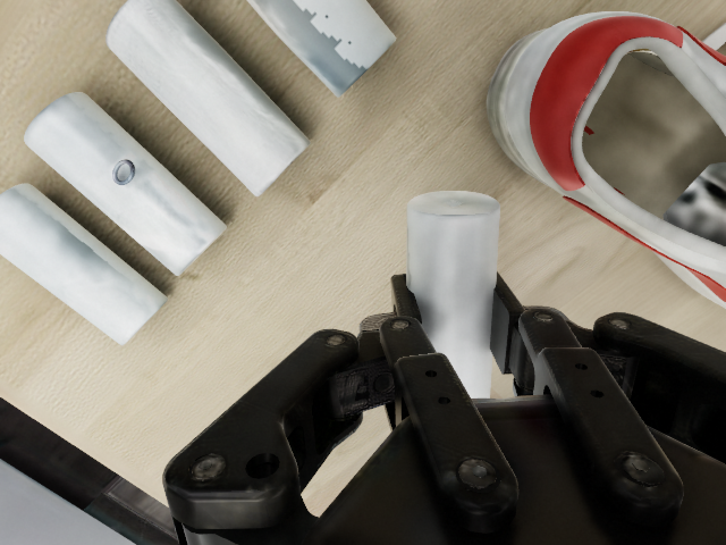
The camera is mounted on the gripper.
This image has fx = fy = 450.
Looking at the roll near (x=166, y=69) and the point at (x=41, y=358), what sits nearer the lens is the roll near (x=166, y=69).
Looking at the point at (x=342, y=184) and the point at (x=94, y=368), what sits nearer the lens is the point at (x=342, y=184).
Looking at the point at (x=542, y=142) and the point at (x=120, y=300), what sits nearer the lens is the point at (x=542, y=142).
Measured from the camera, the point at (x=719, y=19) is 18.8 cm away.
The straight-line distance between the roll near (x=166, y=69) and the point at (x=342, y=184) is 8.5 cm.
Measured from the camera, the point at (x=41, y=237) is 19.5 cm away.
